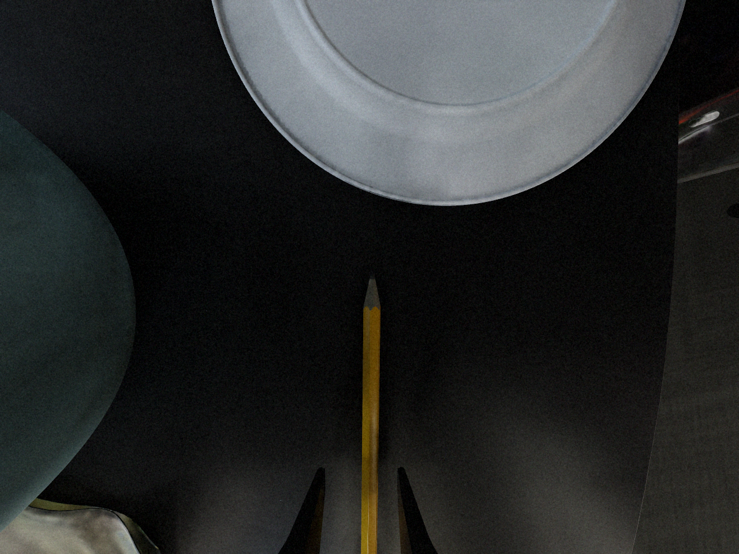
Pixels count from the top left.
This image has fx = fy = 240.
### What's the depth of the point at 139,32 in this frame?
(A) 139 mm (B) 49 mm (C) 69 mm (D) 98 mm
(D) 98 mm

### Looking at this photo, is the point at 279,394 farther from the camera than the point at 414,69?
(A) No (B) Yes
(B) Yes

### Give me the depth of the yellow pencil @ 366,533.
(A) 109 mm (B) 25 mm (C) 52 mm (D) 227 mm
(A) 109 mm

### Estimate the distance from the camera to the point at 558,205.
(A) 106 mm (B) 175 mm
(A) 106 mm

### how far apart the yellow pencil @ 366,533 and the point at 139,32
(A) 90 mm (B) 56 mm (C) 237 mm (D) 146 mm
(C) 237 mm

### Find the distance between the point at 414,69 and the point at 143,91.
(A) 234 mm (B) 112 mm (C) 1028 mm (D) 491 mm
(B) 112 mm

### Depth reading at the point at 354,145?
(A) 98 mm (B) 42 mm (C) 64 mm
(A) 98 mm

